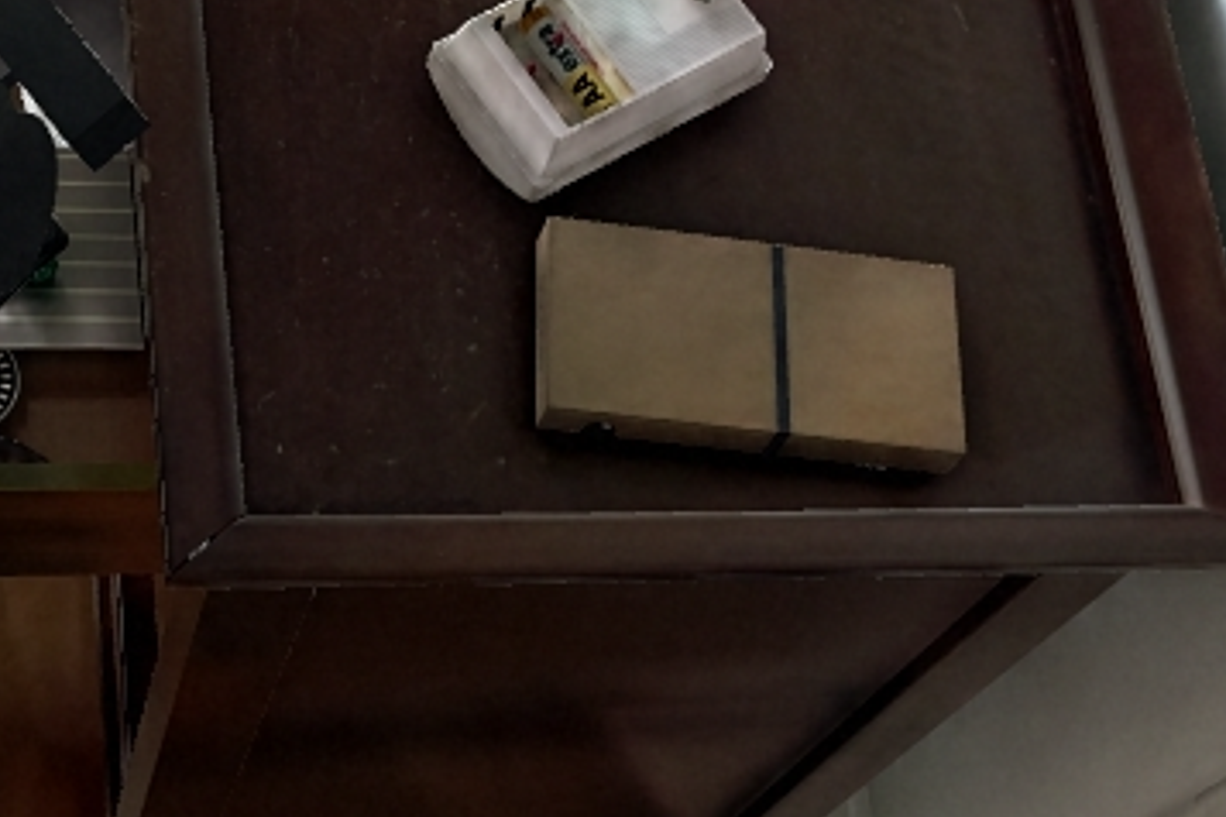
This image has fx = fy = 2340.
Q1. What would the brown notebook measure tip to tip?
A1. At its longest, the brown notebook measures roughly 16.5 centimetres.

